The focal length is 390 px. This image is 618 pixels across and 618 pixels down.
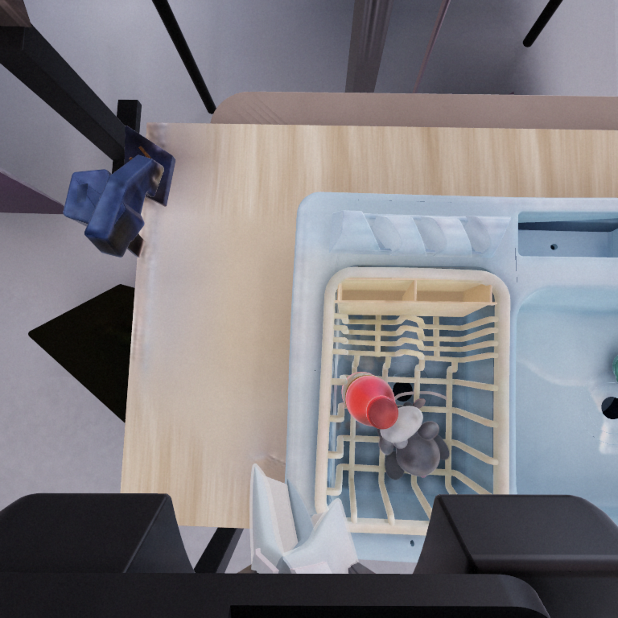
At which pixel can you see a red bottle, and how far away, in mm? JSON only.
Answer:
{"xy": [364, 386], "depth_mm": 256}

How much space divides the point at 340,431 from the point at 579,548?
0.306m

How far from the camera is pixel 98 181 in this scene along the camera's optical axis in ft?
1.059

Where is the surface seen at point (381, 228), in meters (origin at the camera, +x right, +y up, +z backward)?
(0.052, 0.058, -0.286)

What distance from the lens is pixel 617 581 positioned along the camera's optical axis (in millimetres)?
39

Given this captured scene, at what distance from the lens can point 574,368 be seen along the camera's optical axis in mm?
335

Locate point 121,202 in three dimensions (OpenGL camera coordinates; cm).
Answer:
(-15.2, 8.6, -31.9)

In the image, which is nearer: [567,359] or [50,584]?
[50,584]

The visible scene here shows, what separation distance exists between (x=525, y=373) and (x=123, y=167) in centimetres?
38.2

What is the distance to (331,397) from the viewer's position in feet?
0.937

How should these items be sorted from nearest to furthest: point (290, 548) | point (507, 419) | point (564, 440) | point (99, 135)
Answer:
point (290, 548), point (507, 419), point (564, 440), point (99, 135)

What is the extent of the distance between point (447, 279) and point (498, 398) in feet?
0.296

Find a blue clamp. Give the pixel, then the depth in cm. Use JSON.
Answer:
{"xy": [145, 162], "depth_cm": 34.2}

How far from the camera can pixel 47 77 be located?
766 mm

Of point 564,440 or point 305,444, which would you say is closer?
point 305,444

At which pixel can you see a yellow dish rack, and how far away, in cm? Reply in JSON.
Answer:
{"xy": [413, 294], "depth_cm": 28.5}

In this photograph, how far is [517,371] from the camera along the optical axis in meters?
0.336

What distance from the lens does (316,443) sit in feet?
0.932

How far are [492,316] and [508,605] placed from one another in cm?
27.2

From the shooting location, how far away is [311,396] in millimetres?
287
